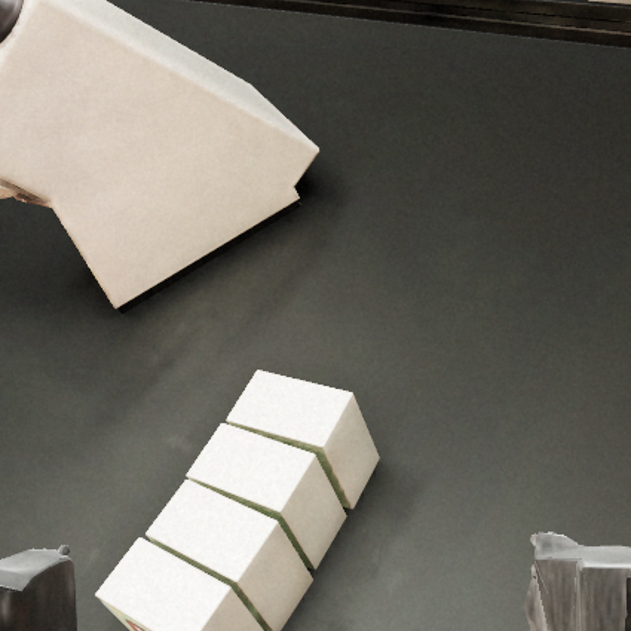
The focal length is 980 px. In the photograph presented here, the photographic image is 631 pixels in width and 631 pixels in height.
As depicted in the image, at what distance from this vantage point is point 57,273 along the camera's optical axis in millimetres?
446

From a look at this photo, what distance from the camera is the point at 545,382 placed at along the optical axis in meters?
0.327

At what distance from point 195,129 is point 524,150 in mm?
135

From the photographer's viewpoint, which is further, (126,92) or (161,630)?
(126,92)

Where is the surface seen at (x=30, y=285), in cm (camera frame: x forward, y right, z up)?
(44.6, -13.0, 1.3)

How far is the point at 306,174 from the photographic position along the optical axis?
441 millimetres

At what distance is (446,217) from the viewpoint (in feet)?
1.296

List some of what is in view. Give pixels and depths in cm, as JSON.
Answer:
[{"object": "small block", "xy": [204, 630], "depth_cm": 26.1}, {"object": "wooden knife block", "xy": [138, 131], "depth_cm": 36.8}]

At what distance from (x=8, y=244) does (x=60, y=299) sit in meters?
0.060

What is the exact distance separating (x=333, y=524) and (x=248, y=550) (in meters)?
0.042

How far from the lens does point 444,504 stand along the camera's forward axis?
307 mm

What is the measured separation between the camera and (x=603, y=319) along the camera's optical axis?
33.8 centimetres

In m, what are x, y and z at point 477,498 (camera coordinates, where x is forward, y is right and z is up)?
(0.305, 0.050, -0.057)

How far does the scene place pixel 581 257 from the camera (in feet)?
1.180

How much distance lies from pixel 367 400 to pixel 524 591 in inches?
3.59

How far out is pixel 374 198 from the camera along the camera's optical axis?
0.416 metres

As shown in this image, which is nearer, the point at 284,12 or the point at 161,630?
the point at 161,630

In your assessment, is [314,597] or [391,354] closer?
[314,597]
